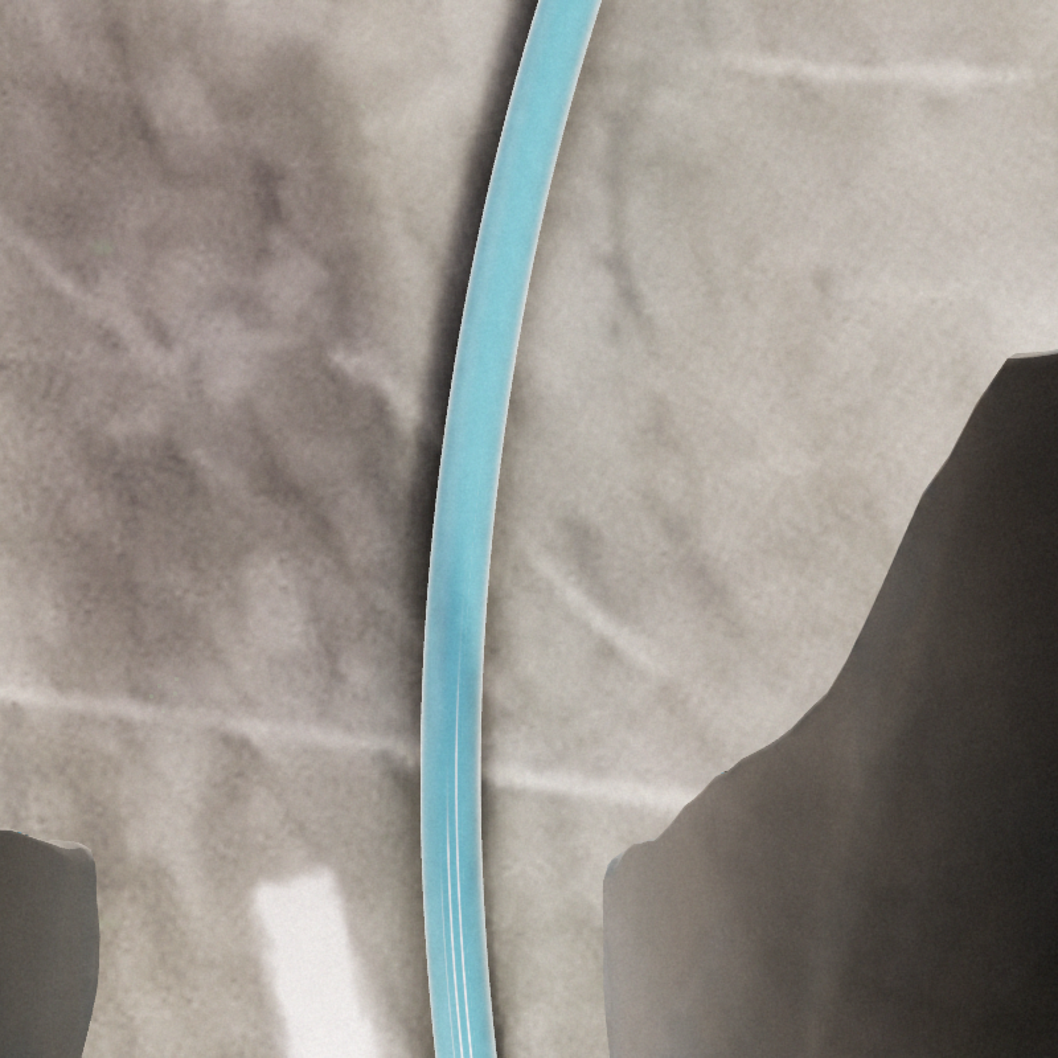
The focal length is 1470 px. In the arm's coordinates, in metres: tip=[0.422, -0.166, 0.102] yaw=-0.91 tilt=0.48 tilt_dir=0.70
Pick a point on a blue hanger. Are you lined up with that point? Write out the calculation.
Blue hanger: at (491, 328)
Where the gripper would land: (380, 777)
Offset right in the image ≈ 0.010 m
Offset up in the image ≈ 0.043 m
Image right, in the arm's axes = (cos(yaw), sin(yaw)) = (cos(-0.91), sin(-0.91)) = (0.614, -0.790)
Image up, in the arm's axes = (-sin(yaw), cos(yaw)) = (0.790, 0.614)
Move = offset right × image right + offset up × image up = 0.010 × (0.614, -0.790) + 0.043 × (0.790, 0.614) = (0.040, 0.019) m
New position = tip + move = (0.422, -0.166) + (0.040, 0.019) = (0.462, -0.147) m
Length of the move = √(0.040² + 0.019²) = 0.044 m
Lined up (within 0.02 m)? 0.044 ≥ 0.02, so no
